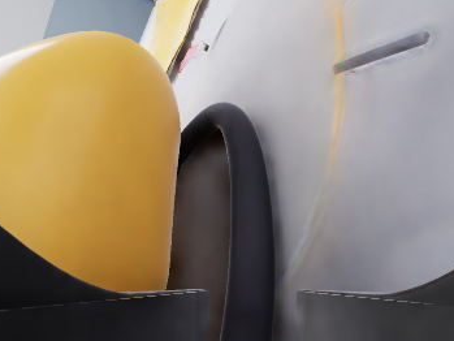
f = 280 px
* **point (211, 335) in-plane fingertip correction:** left: 2 cm; down: 6 cm
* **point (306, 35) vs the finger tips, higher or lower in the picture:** higher
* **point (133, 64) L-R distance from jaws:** left: 5 cm
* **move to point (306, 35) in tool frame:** right: 3 cm; up: 9 cm; forward: 10 cm
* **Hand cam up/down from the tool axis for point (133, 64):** up
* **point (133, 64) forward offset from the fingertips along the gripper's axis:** 5 cm
